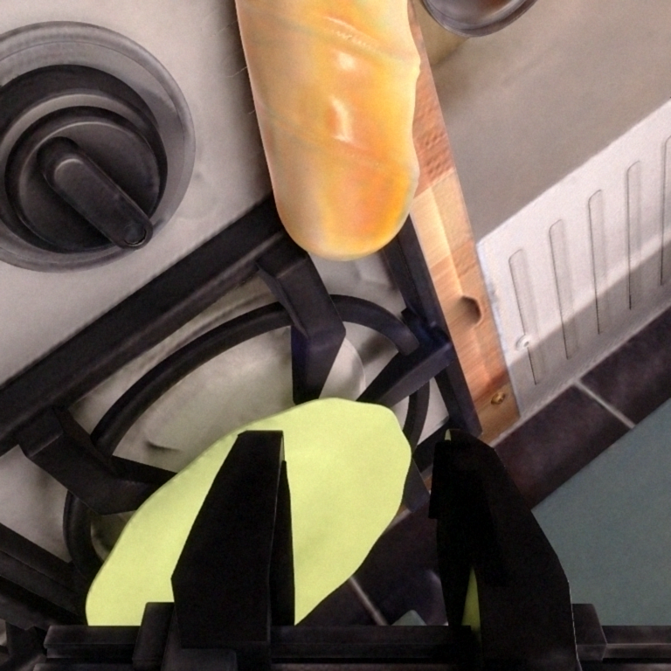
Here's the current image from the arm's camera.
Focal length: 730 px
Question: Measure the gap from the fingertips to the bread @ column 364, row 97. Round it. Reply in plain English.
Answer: Right now, the bread @ column 364, row 97 is 7 centimeters from the gripper tips.

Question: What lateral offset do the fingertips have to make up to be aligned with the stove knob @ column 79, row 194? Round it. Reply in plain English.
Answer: The sideways correction needed to align the end effector with the stove knob @ column 79, row 194 is 5 centimeters to the left.

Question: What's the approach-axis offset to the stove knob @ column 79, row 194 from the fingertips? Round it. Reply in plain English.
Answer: Ignoring sideways offset, the stove knob @ column 79, row 194 is ahead of the fingertips along the tool axis by 1 centimeter.

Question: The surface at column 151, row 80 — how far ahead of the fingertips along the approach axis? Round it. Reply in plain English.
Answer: Along the tool axis, the surface at column 151, row 80 sits beyond the tool tip by 4 centimeters.

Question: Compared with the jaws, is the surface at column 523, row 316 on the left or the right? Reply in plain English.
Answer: To center on the surface at column 523, row 316, the arm must translate right.

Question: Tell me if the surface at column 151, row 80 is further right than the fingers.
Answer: nope

